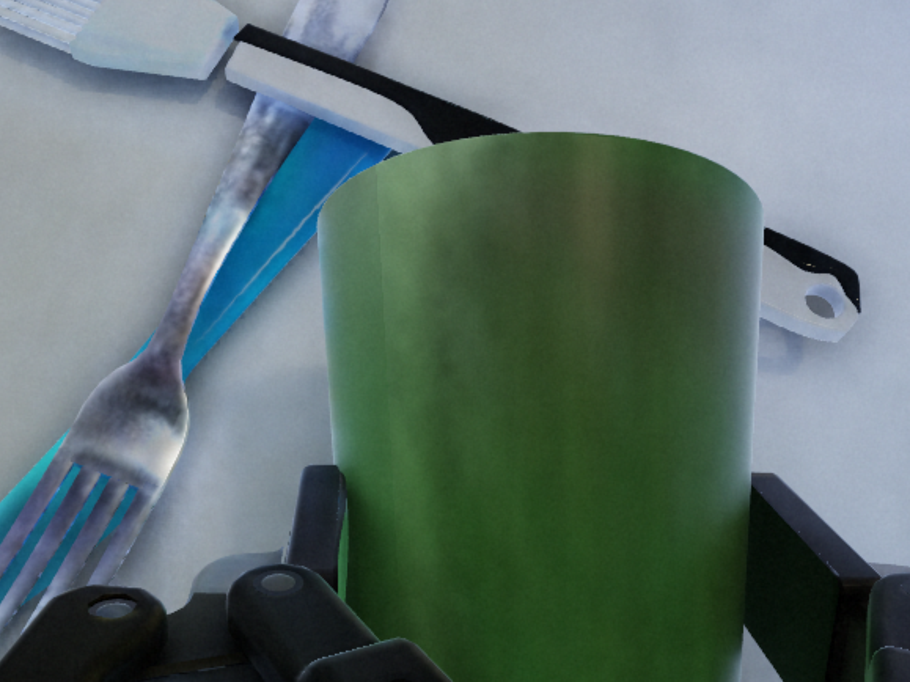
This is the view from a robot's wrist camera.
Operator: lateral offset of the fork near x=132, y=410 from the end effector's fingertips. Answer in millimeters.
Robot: Left by 80 millimeters.
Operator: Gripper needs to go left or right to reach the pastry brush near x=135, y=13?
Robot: Left.
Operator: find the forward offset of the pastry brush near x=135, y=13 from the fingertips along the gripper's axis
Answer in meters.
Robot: About 0.110 meters.
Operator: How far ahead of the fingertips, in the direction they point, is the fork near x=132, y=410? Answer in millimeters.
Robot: About 54 millimeters.
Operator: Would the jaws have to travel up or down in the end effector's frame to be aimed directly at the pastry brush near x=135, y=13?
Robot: Up.
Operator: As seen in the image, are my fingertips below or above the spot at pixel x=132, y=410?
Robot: Below.
